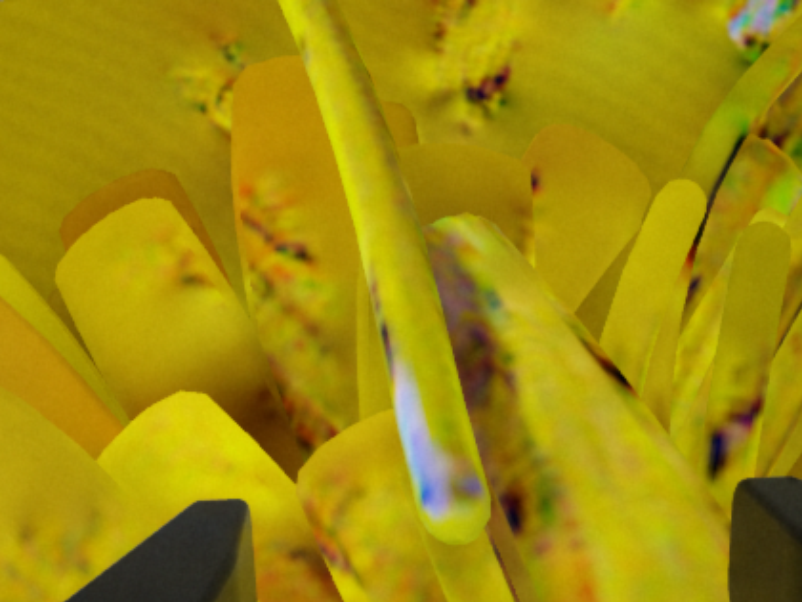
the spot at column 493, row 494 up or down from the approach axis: Down.
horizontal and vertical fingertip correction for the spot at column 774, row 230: Right by 42 mm; up by 5 mm.
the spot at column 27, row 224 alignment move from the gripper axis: Left by 75 mm; down by 30 mm.
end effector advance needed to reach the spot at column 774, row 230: 71 mm.
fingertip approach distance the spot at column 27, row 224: 196 mm.
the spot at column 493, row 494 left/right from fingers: Right by 7 mm.
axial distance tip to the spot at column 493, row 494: 49 mm.
